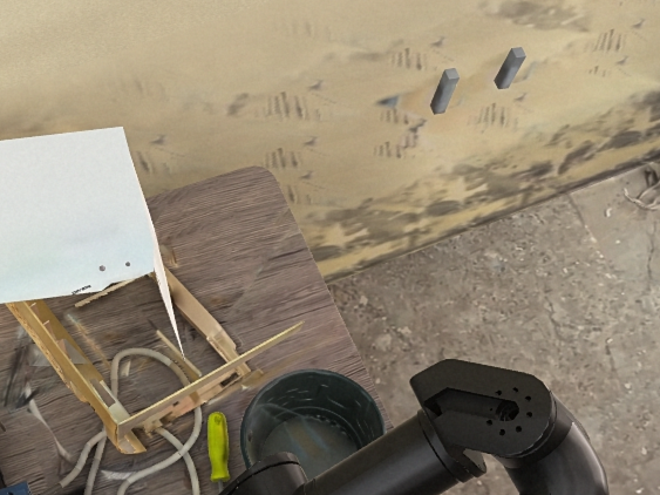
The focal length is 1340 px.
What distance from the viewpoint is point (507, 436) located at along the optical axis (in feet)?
3.786

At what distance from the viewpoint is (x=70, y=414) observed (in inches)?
66.93

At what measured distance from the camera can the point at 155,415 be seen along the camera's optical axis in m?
1.693

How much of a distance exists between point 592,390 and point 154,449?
44.34 inches

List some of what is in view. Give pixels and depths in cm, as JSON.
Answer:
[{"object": "white power cord", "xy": [196, 488], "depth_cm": 166.2}, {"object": "yellow-green screwdriver", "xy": [213, 429], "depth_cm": 168.3}, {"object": "white metal casing", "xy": [89, 188], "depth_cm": 154.4}]

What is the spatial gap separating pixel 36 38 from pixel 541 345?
4.295 feet

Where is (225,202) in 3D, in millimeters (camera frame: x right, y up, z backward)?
(-145, 62, -1861)

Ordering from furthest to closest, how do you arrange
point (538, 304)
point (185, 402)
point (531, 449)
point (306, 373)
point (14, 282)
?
point (538, 304), point (185, 402), point (306, 373), point (14, 282), point (531, 449)

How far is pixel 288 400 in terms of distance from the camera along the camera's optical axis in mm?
1629

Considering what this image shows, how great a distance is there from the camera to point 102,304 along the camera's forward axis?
1.774 m

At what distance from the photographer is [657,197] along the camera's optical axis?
2.778 meters

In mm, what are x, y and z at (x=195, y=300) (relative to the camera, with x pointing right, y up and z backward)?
(-178, -71, -1771)

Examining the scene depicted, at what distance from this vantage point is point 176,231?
72.17 inches

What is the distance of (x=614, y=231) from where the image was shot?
2.731 m

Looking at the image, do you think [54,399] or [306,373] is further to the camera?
[54,399]

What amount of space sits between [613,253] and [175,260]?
118.0 centimetres

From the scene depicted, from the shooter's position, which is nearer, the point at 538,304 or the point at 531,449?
the point at 531,449

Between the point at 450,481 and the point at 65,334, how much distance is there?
692 mm
